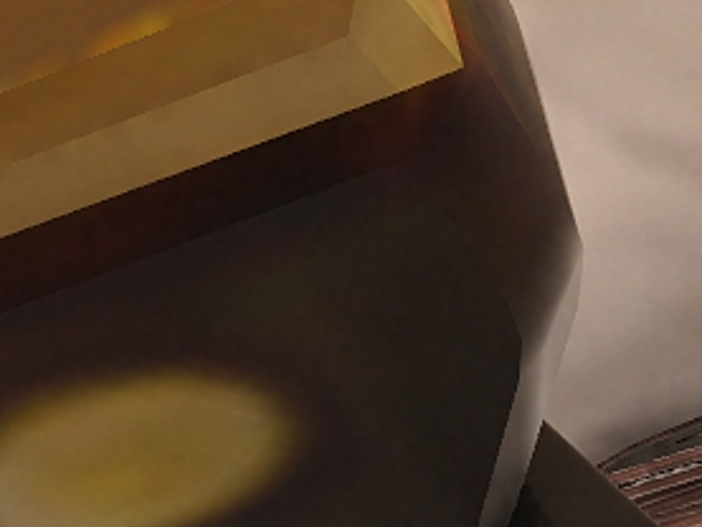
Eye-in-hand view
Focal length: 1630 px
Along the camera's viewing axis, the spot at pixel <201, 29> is 64 millimetres out.
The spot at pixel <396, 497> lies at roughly 87 millimetres from the camera.
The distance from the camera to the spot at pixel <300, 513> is 88 millimetres.
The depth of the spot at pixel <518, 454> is 90 millimetres.
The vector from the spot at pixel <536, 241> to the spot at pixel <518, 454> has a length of 16 millimetres.
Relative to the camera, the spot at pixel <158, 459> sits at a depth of 83 millimetres.
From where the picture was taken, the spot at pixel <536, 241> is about 78 millimetres away.
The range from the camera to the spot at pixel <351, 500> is 87 millimetres.
